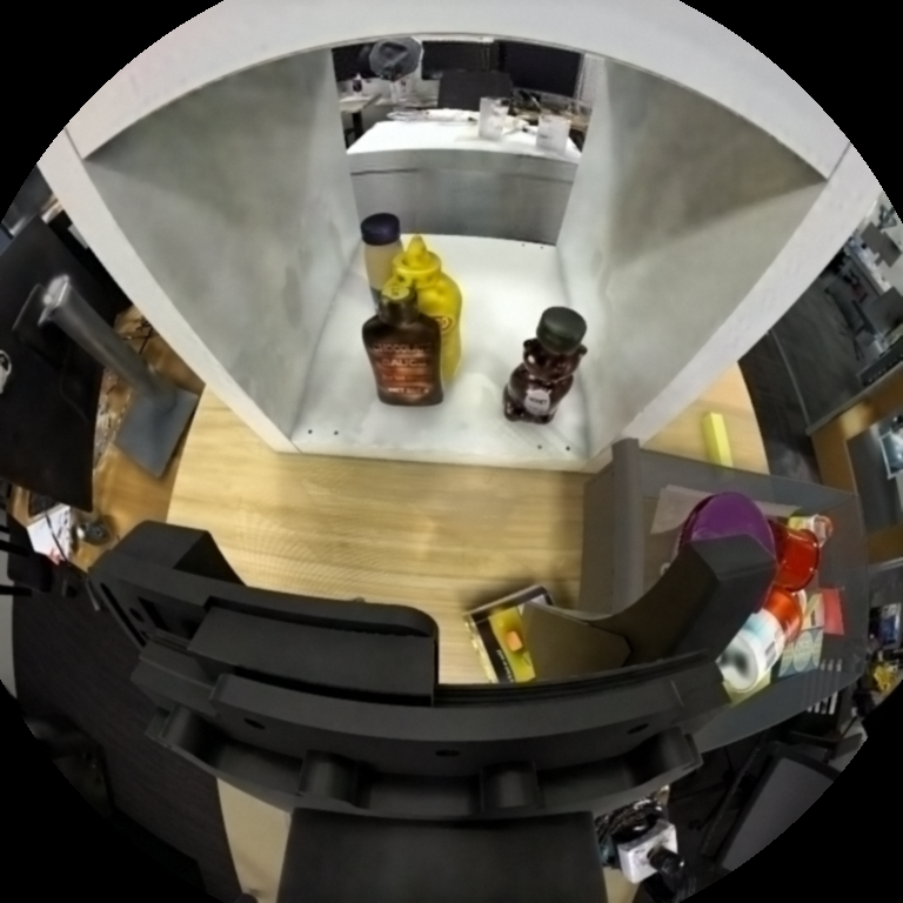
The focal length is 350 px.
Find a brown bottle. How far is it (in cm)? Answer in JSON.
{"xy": [400, 347], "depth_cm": 28.1}
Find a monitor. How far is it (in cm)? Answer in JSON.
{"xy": [155, 420], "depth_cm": 54.0}
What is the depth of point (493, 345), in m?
0.416
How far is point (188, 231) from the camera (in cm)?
15.0
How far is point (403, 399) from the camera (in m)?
0.361
